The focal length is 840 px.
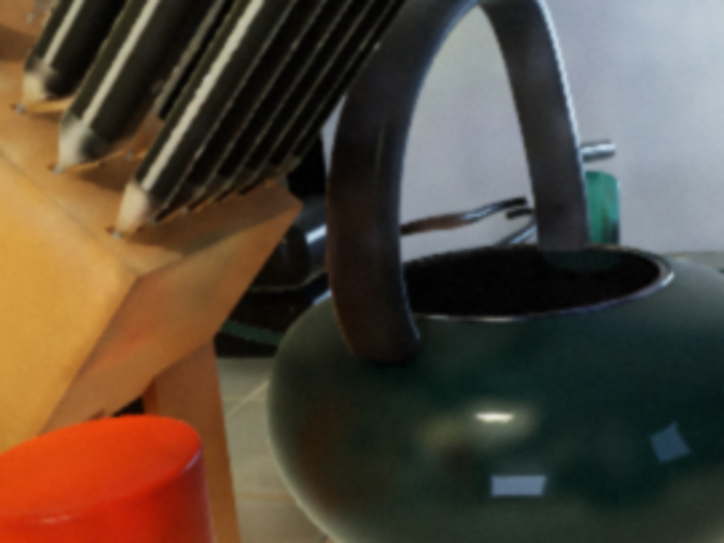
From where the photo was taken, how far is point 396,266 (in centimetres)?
27.4

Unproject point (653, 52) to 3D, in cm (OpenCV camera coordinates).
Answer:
(25.1, -19.1, 71.4)

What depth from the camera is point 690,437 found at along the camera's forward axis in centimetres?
26.3

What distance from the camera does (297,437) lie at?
0.31m

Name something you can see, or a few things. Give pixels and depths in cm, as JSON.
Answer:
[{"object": "dark green kettle", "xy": [447, 474], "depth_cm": 26.7}]

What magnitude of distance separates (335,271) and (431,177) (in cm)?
54.3

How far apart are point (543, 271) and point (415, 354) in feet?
0.58

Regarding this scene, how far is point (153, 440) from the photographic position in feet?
0.56

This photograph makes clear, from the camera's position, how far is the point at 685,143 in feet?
2.38

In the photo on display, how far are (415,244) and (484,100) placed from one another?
0.16 m

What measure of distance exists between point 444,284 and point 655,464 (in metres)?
0.20

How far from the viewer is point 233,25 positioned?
0.18 metres

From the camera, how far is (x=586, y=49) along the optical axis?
73.2cm

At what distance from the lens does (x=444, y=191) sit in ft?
2.65

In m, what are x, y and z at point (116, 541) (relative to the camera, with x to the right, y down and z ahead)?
(-0.041, 0.044, 0.146)
